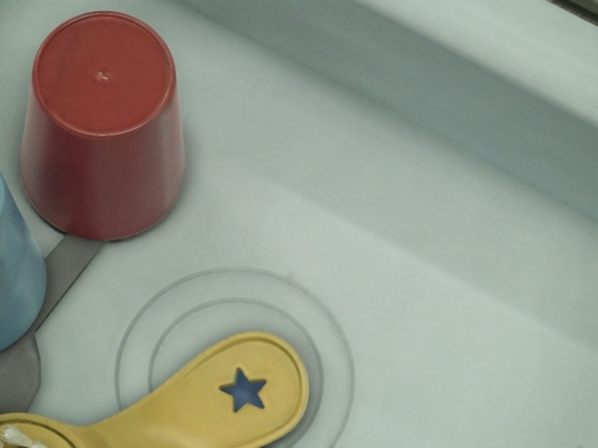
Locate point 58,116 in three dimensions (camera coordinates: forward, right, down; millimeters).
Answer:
(554, -56, -25)

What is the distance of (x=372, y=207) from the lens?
0.611 metres

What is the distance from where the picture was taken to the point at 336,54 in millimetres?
598

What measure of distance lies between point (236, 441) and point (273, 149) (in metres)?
0.078

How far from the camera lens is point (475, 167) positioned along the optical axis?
2.001 ft

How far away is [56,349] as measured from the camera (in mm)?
595

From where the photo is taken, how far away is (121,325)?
1.963 ft

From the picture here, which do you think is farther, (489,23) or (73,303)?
(73,303)

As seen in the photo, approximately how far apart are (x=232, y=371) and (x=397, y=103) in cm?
8.0

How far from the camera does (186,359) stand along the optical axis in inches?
23.58

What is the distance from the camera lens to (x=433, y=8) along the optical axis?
0.564 meters

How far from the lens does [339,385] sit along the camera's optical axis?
598 mm

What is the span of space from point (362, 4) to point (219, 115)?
0.211 ft

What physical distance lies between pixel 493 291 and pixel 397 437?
0.151 ft

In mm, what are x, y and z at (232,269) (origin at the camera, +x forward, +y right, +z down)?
(605, -17, 12)

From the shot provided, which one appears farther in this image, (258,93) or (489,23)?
(258,93)

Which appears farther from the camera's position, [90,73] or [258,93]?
[258,93]

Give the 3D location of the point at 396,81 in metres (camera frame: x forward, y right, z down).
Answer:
(0.594, 0.024, -0.035)

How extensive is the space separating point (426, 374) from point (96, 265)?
3.45 inches

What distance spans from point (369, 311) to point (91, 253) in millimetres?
72

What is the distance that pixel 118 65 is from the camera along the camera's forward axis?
562mm
